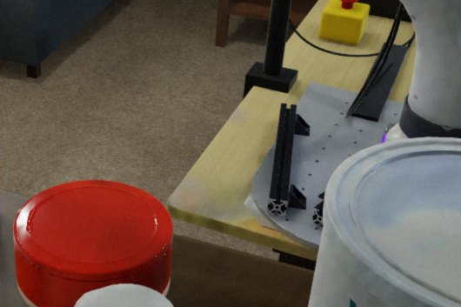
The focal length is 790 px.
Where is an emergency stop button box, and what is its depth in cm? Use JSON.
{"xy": [350, 23], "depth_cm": 153.8}
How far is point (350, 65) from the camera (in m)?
1.487
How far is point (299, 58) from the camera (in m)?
1.506
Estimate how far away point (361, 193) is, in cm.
26.1
